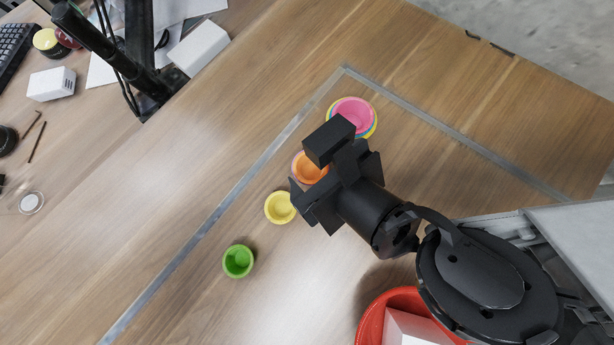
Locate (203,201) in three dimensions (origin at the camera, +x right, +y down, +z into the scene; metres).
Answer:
(-0.196, 0.054, 0.343)

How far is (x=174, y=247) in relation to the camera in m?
0.327

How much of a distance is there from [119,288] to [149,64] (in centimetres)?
44.5

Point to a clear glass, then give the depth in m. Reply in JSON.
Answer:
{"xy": [15, 205], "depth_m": 0.378}

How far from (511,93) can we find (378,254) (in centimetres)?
44.5

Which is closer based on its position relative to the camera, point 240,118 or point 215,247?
point 215,247

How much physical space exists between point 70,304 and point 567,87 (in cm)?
99.3

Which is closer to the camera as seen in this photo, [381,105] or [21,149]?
[381,105]

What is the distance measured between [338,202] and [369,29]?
0.425 m

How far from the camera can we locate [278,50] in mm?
412

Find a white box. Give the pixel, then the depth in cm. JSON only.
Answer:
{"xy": [59, 77], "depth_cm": 46.9}

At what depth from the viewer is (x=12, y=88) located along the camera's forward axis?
50.6 cm

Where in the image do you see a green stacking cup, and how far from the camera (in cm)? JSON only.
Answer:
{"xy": [240, 261], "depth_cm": 31.2}

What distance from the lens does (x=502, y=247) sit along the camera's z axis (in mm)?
116

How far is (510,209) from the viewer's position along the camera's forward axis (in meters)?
0.306

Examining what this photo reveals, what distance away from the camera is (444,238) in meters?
0.124

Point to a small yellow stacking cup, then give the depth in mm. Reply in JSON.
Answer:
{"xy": [281, 212], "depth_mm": 327}

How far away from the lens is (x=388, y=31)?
405 mm

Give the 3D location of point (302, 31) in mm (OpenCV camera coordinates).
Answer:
(-9, -327, 420)

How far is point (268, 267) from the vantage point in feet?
1.015

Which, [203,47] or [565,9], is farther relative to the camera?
[203,47]
